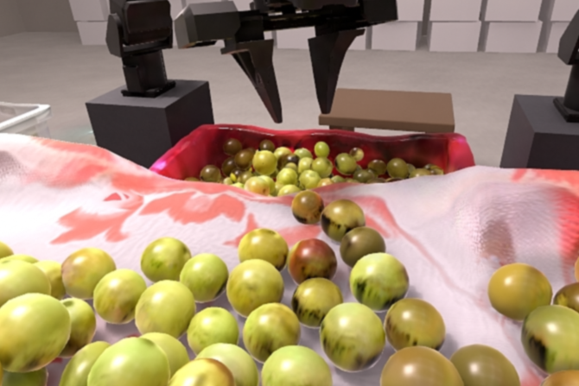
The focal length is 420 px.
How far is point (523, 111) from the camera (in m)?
0.533
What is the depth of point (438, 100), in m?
0.926
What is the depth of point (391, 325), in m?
0.214
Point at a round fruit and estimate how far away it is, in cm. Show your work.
Position in the image: (354, 334)
Opposite edges: (320, 340), (385, 333)
Size in pixels = sqrt((385 - 320)^2 + (340 - 333)^2) = 65 px
Physical size: about 3.3 cm
Distance from the camera = focal length * physical size / size in pixels = 420 * 3.3 / 65 = 21.3 cm
